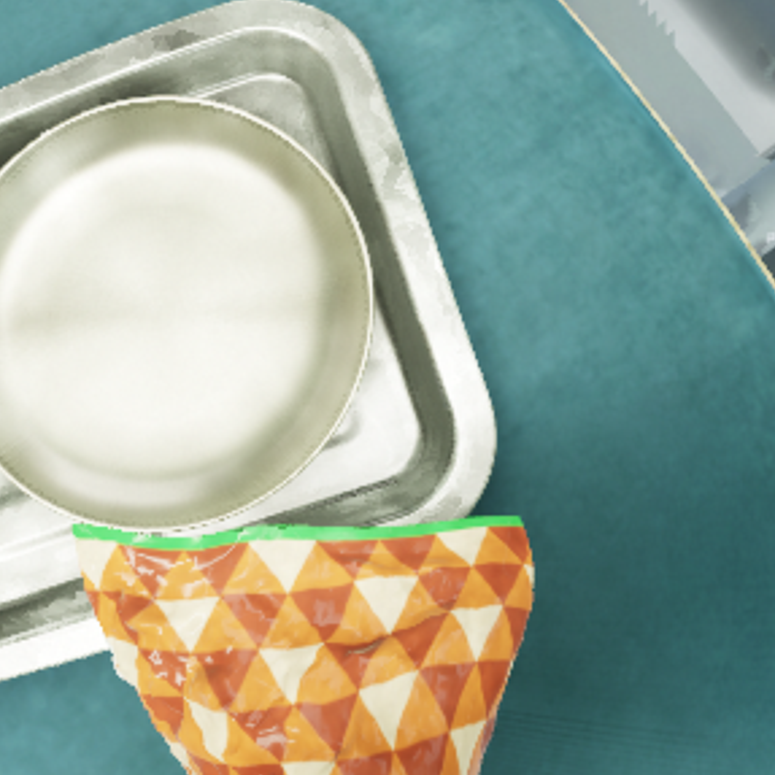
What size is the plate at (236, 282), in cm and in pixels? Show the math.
Physical size: about 13.8 cm
Opposite edges: (0, 472), (315, 156)
Apparent size = sqrt((315 - 0)^2 + (472 - 156)^2) = 446 px
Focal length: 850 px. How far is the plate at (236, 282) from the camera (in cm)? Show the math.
Distance = focal length * physical size / apparent size = 850 * 13.8 / 446 = 26.3 cm
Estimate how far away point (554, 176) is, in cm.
26.1
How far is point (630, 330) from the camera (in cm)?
26.4
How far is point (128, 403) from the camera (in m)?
0.265
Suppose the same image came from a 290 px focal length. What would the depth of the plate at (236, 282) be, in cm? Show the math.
Distance = focal length * physical size / apparent size = 290 * 13.8 / 446 = 9.0 cm
